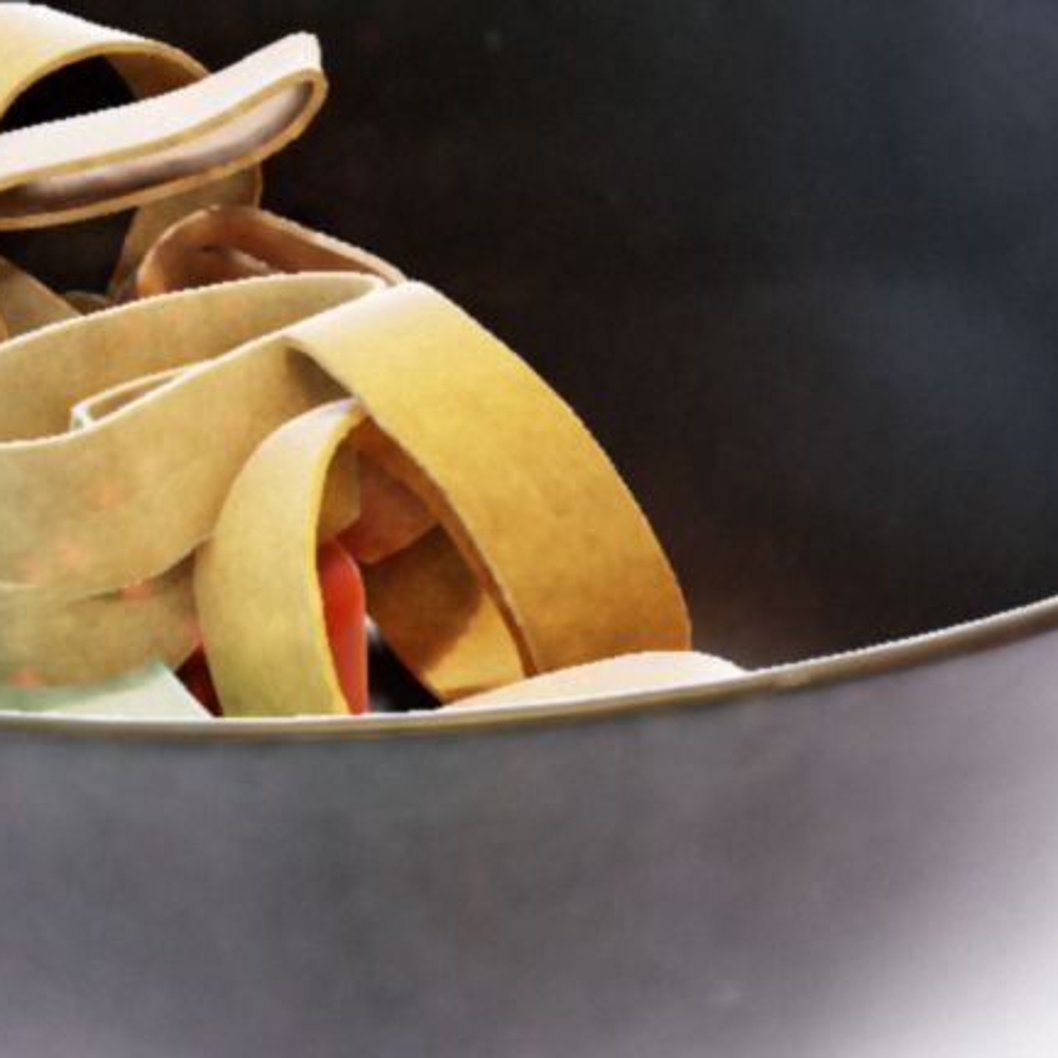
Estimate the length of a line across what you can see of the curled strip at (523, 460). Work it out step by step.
Actual size ~ 1.2 cm
Edge pixels: (455, 513), (577, 419)
Size in pixels = sqrt((577 - 455)**2 + (513 - 419)**2) = 154 px
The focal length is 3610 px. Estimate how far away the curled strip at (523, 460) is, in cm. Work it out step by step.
Depth = focal length * actual size / size in pixels = 3610 * 1.2 / 154 = 28.1 cm
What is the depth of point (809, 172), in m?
0.329
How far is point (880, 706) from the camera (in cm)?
19.2
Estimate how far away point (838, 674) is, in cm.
19.0
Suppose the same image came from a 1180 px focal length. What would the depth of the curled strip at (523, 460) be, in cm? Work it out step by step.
Depth = focal length * actual size / size in pixels = 1180 * 1.2 / 154 = 9.2 cm
